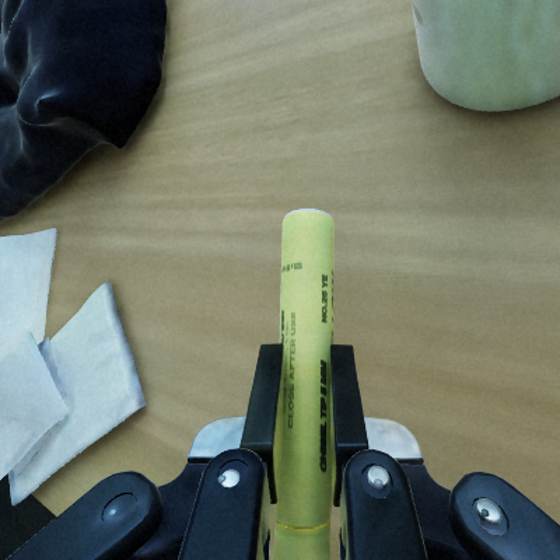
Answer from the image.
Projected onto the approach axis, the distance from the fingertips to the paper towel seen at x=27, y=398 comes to 14.0 centimeters.
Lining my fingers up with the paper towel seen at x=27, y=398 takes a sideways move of 24.8 centimeters left.
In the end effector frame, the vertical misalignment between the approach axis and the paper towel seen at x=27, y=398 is 16.0 centimeters down.
